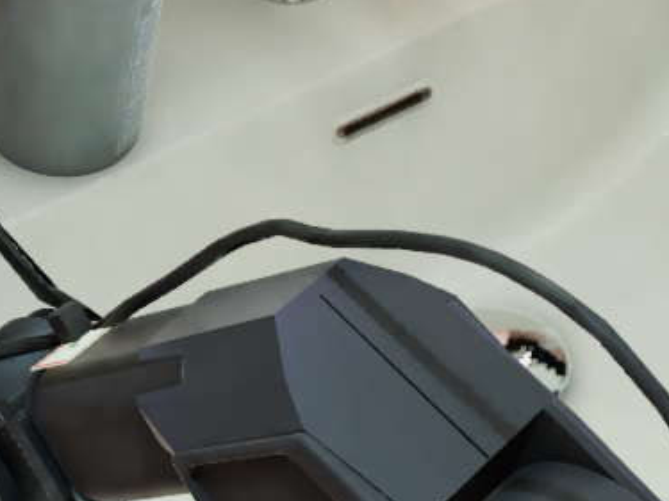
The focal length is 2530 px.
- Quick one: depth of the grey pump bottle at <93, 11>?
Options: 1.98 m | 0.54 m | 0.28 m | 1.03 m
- 1.03 m
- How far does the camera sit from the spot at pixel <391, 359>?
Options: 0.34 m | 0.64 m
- 0.64 m
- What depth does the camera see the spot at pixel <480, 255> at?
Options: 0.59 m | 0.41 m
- 0.59 m
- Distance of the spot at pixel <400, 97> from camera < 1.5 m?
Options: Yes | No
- Yes
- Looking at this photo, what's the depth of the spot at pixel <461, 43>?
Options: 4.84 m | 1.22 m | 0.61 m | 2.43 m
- 1.22 m
